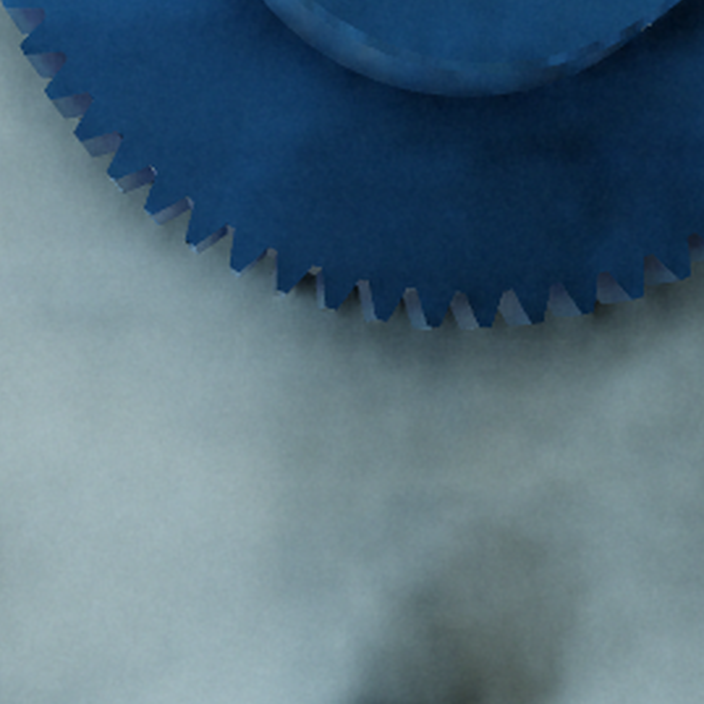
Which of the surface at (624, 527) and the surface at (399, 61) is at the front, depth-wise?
the surface at (399, 61)
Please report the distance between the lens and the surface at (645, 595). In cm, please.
about 12.7 cm
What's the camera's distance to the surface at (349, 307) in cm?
about 12.6 cm
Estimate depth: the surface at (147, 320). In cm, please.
about 12.5 cm
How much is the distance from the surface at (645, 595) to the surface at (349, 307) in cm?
about 2.8 cm
